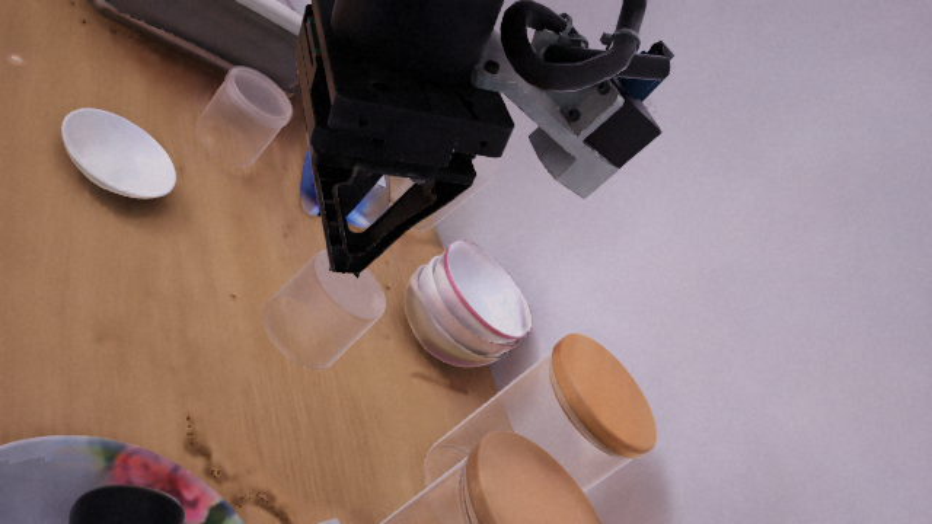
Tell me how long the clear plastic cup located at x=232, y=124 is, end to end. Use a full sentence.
Based on the photo, the length of the clear plastic cup located at x=232, y=124 is estimated at 9.1 centimeters.
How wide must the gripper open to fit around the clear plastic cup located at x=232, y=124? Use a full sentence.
The real width of the clear plastic cup located at x=232, y=124 is roughly 6.0 centimeters.
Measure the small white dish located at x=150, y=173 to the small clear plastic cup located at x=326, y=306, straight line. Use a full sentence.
The estimated distance from the small clear plastic cup located at x=326, y=306 to the small white dish located at x=150, y=173 is 17.5 centimeters.
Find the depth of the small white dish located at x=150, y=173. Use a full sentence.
Seen from the camera, the small white dish located at x=150, y=173 lies at a depth of 63.4 centimeters.
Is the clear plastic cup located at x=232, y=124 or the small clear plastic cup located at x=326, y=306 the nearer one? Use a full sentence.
The clear plastic cup located at x=232, y=124 and the small clear plastic cup located at x=326, y=306 differ in depth, and the closer of them is the small clear plastic cup.
